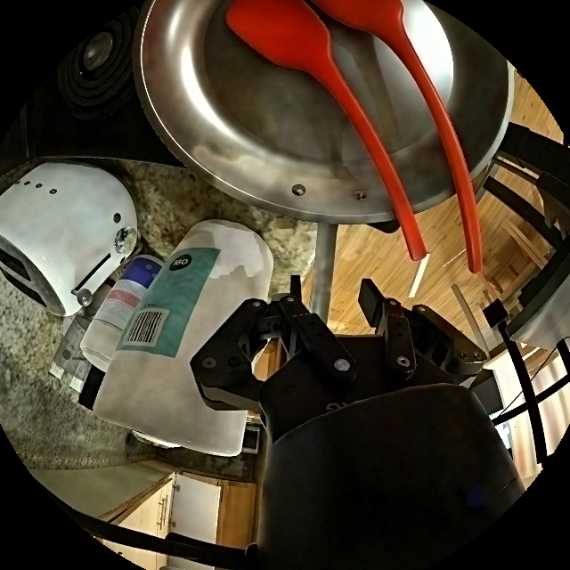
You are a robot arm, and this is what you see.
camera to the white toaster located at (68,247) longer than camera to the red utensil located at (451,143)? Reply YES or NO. YES.
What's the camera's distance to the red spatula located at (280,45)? It's 9.0 centimeters away.
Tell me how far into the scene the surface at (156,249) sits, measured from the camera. Roughly 34.7 centimeters from the viewpoint.
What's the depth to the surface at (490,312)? I'd say 44.7 centimeters.
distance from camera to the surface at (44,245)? I'd estimate 12.6 centimeters.
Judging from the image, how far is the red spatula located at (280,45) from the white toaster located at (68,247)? About 28.1 centimeters apart.
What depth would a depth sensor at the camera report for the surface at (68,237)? 15.4 centimeters from the camera.
